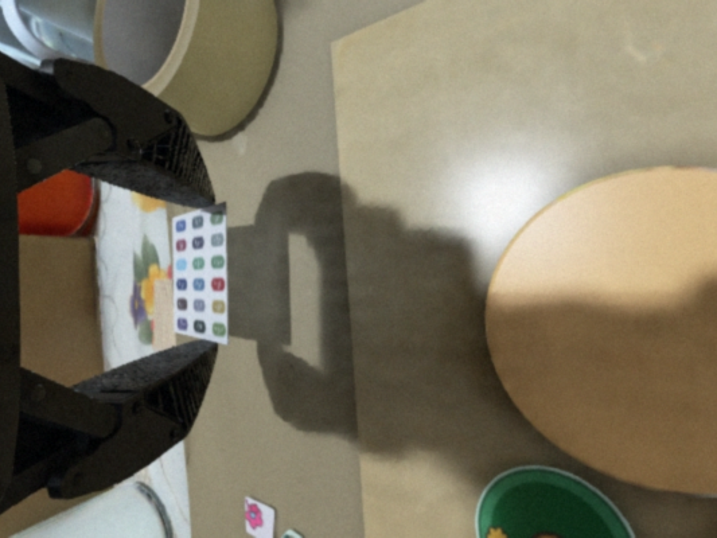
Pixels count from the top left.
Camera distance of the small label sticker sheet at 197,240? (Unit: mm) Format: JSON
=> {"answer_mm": 193}
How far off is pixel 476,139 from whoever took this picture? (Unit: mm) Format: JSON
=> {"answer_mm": 149}
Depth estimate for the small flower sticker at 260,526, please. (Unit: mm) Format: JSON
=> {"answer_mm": 214}
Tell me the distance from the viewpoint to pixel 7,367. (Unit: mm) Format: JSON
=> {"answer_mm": 65}
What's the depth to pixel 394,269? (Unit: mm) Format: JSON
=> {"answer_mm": 169}
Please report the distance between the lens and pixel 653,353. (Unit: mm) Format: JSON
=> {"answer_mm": 107}
